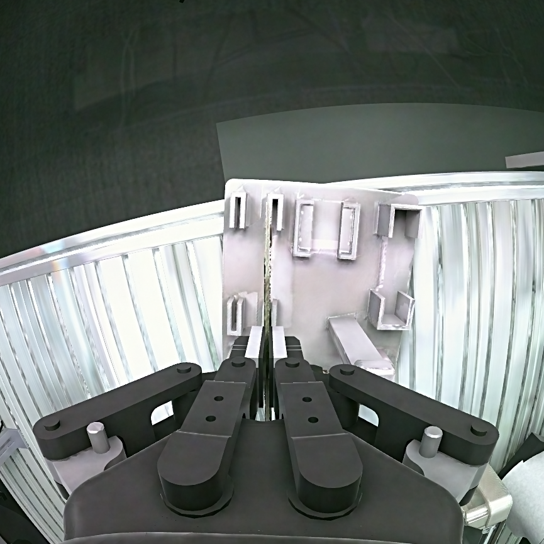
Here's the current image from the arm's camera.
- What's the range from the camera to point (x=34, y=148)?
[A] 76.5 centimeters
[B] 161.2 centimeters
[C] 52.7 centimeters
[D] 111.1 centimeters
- D
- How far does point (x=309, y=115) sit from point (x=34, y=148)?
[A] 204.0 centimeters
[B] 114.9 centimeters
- B
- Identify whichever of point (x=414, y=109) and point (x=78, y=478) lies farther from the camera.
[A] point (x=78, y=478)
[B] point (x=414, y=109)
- B
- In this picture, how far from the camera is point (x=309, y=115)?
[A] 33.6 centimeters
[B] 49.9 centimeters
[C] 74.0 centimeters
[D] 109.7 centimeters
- D
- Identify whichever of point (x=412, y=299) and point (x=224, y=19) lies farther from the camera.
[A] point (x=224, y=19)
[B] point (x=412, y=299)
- A
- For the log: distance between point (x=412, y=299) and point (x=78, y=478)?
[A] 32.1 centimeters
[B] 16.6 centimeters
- A
